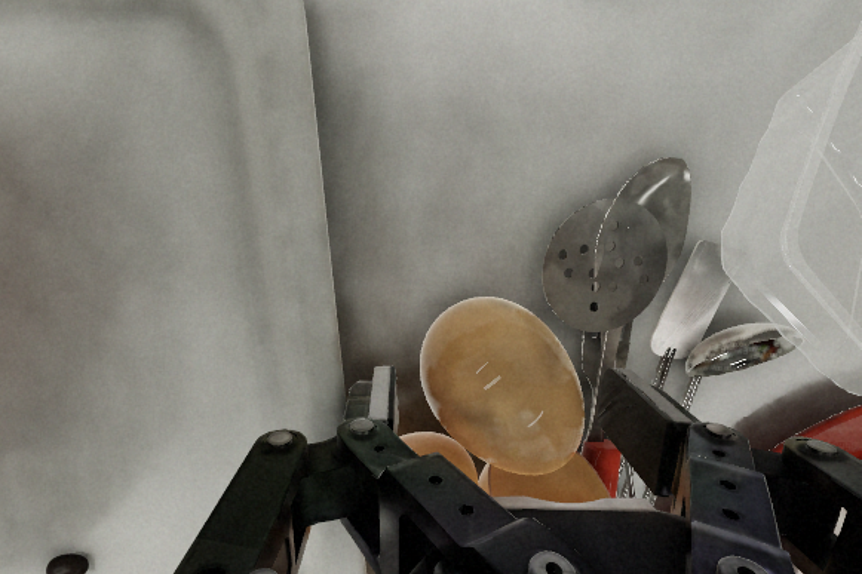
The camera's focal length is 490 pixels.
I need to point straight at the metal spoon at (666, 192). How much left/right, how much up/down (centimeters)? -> Right 5.8 cm and up 6.4 cm
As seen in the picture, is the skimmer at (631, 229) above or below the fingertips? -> Above
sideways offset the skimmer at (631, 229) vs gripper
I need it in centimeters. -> Right 4.8 cm
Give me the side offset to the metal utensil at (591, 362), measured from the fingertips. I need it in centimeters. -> Right 4.0 cm
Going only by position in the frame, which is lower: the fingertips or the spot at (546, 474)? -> The spot at (546, 474)
